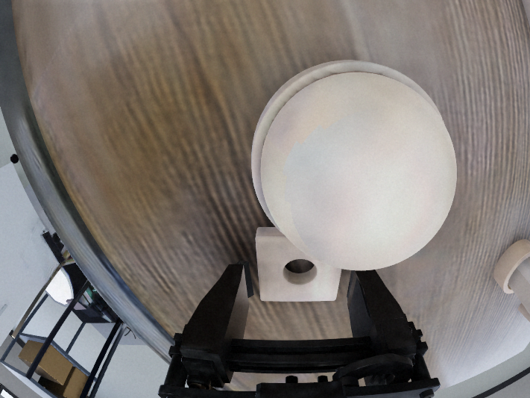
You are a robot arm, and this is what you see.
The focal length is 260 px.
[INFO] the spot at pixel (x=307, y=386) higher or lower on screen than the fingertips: lower
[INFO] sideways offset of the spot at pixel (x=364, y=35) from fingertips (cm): right by 2.5
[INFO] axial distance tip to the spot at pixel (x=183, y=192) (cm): 1.5
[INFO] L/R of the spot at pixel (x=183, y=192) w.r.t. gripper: left
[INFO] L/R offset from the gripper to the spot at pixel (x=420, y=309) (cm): right by 9.1
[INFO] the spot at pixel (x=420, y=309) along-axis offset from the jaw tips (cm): 1.5
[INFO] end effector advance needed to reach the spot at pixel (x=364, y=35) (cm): 1.4
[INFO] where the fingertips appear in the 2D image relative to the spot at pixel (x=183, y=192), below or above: below
